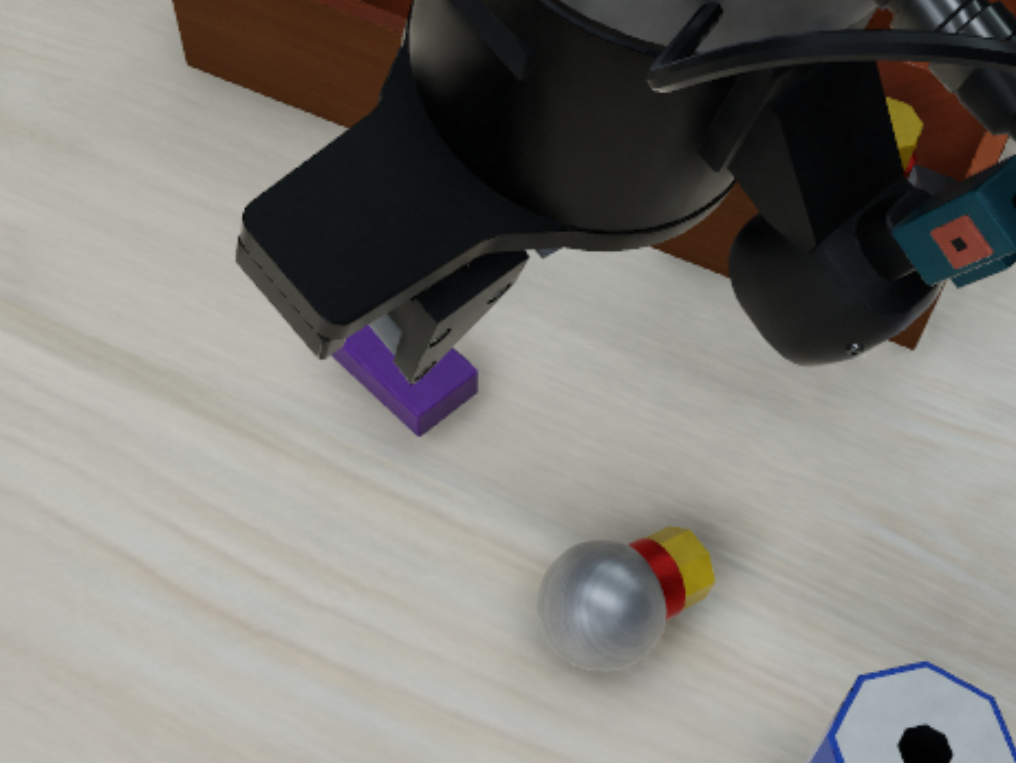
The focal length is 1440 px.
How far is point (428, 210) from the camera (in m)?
0.24
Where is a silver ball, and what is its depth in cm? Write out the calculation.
Location: (607, 627)
Edges: (535, 608), (685, 601)
Span in pixels = sqrt((685 - 535)^2 + (608 - 601)^2) = 150 px
Actual span ≈ 3.9 cm
Distance = focal length * actual span / span in pixels = 1440 * 3.9 / 150 = 37.4 cm
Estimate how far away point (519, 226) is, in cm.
24.7
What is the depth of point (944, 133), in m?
0.44
